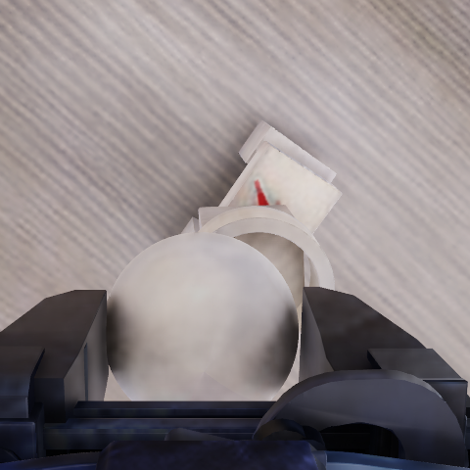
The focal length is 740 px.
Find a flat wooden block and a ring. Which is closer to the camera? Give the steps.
Flat wooden block: pixel (303, 199), depth ≈ 24.5 cm
Ring: pixel (318, 270), depth ≈ 20.2 cm
Comparison: 20.2 < 24.5
Closer to the camera: ring
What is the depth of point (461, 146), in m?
0.286
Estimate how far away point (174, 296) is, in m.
0.144
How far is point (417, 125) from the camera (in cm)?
28.4
